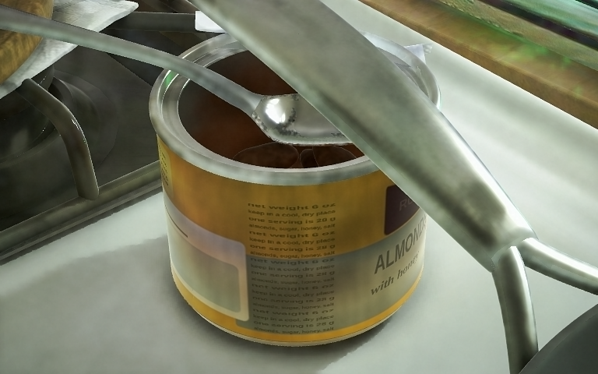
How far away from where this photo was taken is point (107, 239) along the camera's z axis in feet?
1.283

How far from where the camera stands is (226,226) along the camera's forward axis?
0.321 meters

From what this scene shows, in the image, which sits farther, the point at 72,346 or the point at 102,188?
the point at 102,188

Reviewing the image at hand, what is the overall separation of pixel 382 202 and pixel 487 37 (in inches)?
21.96

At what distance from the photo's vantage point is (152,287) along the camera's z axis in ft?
1.217

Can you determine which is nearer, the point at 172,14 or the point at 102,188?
the point at 102,188

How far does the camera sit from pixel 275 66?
27.1cm

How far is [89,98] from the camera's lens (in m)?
0.497

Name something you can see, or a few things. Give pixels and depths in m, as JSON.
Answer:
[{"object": "steel spoon", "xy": [301, 119], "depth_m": 0.350}, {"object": "grate", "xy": [75, 209], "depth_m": 0.394}]

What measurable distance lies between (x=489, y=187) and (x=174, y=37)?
287mm

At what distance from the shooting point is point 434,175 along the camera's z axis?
0.253m

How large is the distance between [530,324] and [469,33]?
64.4 cm

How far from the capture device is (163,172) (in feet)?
1.110

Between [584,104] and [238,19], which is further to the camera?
[584,104]

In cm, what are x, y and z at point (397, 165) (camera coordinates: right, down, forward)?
(2.2, -0.5, 25.4)

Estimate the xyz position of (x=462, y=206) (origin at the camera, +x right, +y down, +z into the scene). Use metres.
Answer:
(0.036, 0.004, 0.250)

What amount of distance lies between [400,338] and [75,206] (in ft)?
0.403

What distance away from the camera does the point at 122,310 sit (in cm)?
36.2
